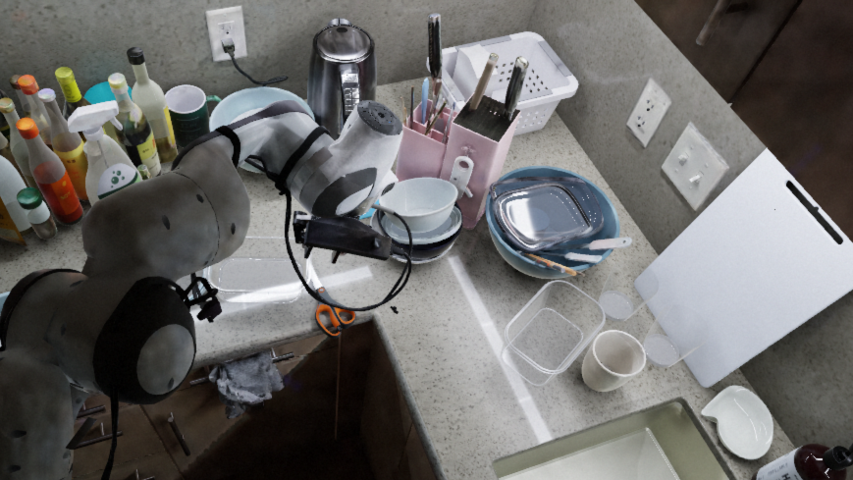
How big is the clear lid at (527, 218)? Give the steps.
Real size ≈ 16.8 cm
Edge pixels: (499, 228), (578, 202)
Size in pixels = √((578 - 499)² + (228 - 202)²) = 83 px
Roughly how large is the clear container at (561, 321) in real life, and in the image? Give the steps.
Real size ≈ 20.0 cm
Edge pixels: (516, 372), (584, 291)
Size in pixels = √((584 - 516)² + (372 - 291)²) = 106 px
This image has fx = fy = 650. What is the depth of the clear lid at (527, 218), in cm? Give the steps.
Distance from the camera = focal length · real size / size in pixels = 650 · 16.8 / 83 = 131.6 cm
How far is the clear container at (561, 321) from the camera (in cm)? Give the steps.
Distance from the camera = focal length · real size / size in pixels = 650 · 20.0 / 106 = 122.6 cm
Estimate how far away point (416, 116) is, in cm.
132.8
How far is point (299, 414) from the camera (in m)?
1.64
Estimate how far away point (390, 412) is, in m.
1.44
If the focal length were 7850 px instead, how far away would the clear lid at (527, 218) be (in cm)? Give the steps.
Distance from the camera = focal length · real size / size in pixels = 7850 · 16.8 / 83 = 1588.9 cm
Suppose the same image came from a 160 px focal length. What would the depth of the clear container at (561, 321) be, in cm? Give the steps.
Distance from the camera = focal length · real size / size in pixels = 160 · 20.0 / 106 = 30.2 cm
